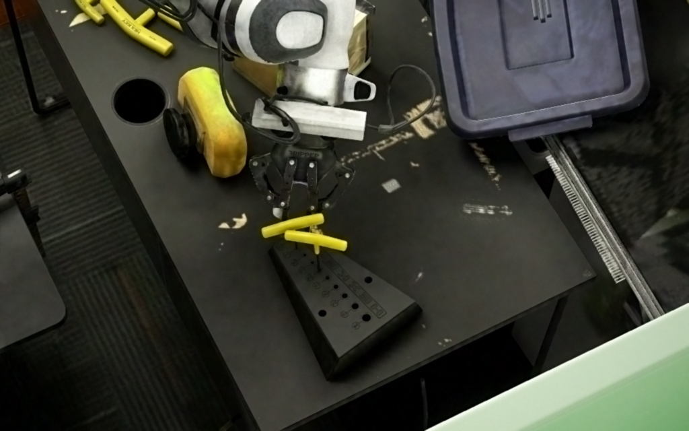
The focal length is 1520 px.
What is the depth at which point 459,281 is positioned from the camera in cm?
201.3

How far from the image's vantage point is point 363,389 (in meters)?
1.94

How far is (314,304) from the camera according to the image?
6.416 feet

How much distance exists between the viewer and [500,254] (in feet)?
6.67

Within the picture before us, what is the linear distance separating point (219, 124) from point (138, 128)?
0.489 feet

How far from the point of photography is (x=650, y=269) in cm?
195.0

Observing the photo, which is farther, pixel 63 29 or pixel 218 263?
pixel 63 29

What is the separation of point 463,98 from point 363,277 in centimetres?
28.9

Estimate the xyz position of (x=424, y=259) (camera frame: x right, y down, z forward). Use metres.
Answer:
(0.107, 0.059, 2.026)

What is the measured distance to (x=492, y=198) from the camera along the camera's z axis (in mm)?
2071

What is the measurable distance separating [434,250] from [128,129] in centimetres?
45.6

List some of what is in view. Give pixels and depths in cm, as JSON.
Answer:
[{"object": "yellow hex key", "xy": [113, 7], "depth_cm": 217.2}]

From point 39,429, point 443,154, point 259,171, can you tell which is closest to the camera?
point 259,171

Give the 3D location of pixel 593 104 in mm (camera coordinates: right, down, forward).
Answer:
(329, -147, 2011)

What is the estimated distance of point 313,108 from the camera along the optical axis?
1839 millimetres

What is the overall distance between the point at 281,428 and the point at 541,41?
0.63 metres

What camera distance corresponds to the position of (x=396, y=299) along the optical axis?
6.398 feet
